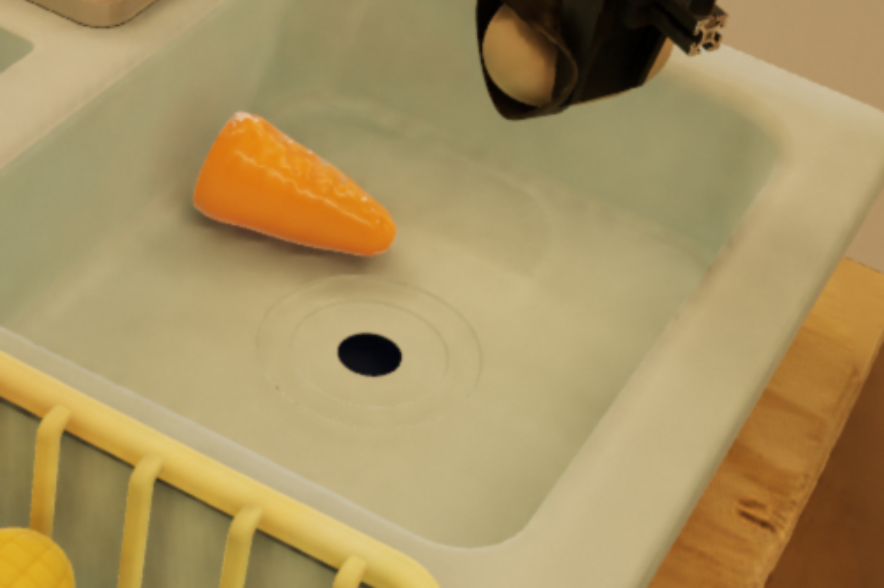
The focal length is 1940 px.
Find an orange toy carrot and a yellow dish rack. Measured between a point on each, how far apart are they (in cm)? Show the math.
Orange toy carrot: at (346, 217), depth ~ 56.2 cm
Yellow dish rack: at (76, 412), depth ~ 42.2 cm
Difference in the image plane ~ 5.7 cm
Depth difference = 56.2 - 42.2 = 14.0 cm
Straight-line distance = sqrt(difference in the image plane**2 + depth difference**2) = sqrt(5.7**2 + 14.0**2) = 15.1 cm
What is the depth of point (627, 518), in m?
0.433
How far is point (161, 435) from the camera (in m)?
0.420
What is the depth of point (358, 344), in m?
0.579
